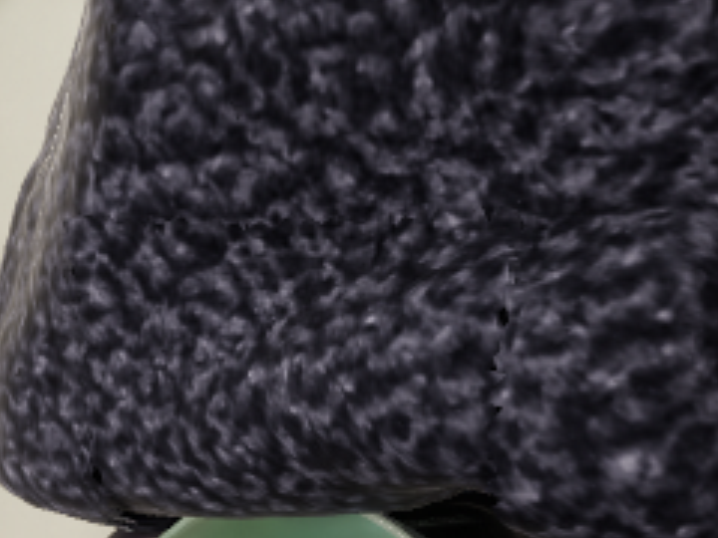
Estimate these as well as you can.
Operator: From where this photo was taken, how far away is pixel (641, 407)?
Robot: 10.2 centimetres.
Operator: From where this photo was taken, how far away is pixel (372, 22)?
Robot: 14.5 centimetres.
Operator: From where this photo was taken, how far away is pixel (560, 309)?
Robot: 11.6 centimetres.
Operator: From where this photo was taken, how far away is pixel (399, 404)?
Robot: 13.1 centimetres.
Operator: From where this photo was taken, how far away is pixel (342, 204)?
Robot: 16.0 centimetres.
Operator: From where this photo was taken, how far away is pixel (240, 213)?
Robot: 17.7 centimetres.
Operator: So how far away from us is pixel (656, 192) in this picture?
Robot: 11.6 centimetres.
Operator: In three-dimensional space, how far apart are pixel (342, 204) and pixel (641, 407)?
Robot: 8.9 centimetres.
